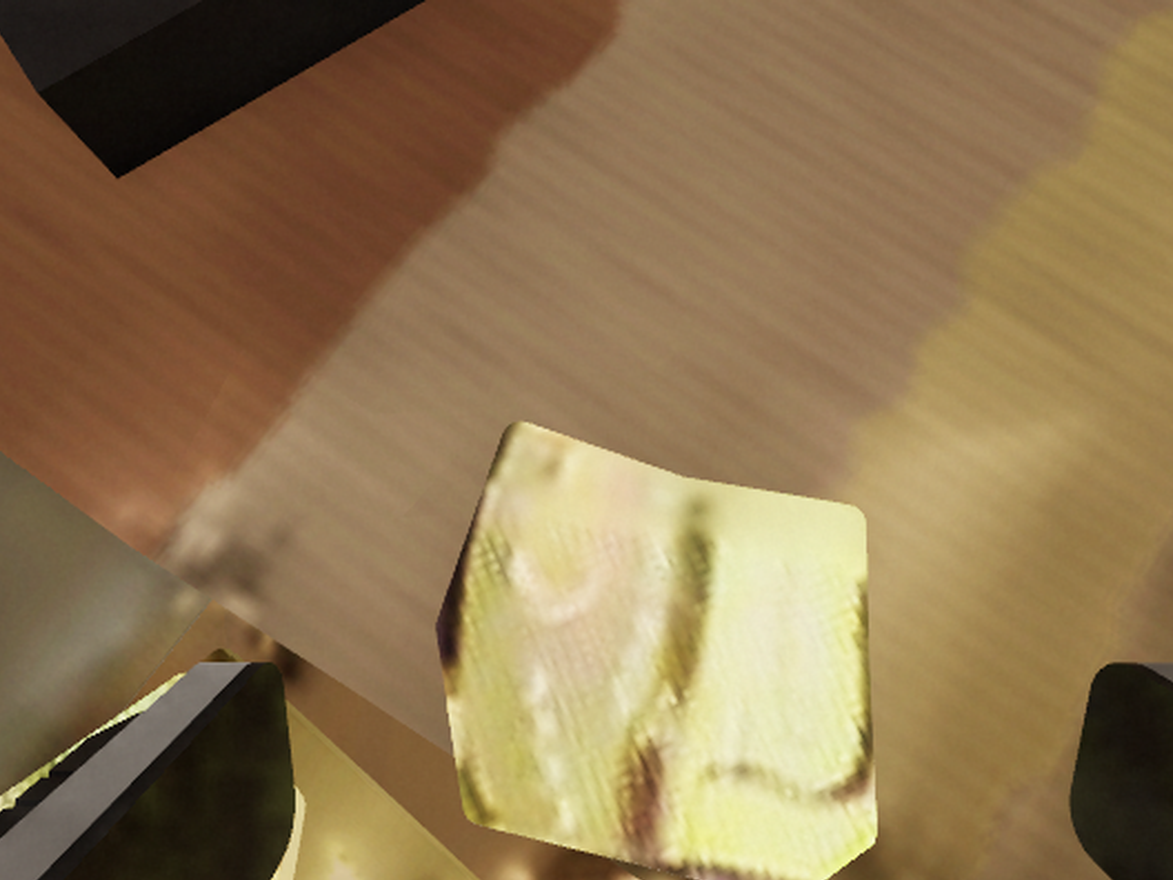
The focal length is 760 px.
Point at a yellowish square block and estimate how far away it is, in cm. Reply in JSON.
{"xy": [703, 654], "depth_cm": 11.5}
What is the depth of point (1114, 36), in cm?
14.6
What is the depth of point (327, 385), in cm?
13.5
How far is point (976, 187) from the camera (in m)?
0.140
